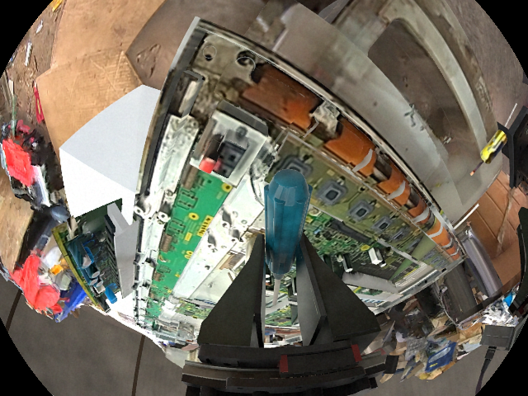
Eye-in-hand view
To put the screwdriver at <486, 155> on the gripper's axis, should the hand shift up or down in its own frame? Up.
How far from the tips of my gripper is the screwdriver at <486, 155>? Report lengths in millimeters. 317mm.
